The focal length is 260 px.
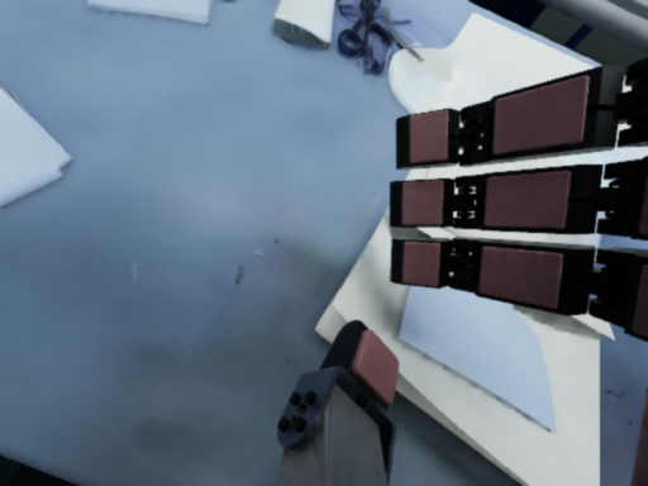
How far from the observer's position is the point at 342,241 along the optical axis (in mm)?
213

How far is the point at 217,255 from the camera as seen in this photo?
7.40 inches

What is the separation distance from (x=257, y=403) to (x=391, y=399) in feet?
0.323

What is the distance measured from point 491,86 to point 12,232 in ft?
1.655

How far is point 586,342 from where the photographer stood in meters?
0.199

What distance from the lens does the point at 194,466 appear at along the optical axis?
0.461 feet

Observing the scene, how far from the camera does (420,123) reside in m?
0.128

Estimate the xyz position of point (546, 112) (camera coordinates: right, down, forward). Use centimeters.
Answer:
(8.8, -5.2, 10.2)

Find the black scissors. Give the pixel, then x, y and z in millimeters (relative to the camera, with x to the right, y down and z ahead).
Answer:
(375, 65), at (61, -212, 305)

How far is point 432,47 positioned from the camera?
36.1 centimetres

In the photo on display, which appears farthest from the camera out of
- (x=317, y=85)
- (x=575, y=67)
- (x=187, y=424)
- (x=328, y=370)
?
(x=575, y=67)

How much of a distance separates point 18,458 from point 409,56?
48.7 centimetres

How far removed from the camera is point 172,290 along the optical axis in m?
0.173

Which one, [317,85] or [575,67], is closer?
[317,85]

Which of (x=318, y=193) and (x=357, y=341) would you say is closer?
(x=357, y=341)

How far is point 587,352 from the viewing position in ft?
0.637

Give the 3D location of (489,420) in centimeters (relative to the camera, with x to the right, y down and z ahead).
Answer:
(9.9, 10.7, 15.4)

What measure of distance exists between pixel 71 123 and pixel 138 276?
0.147m
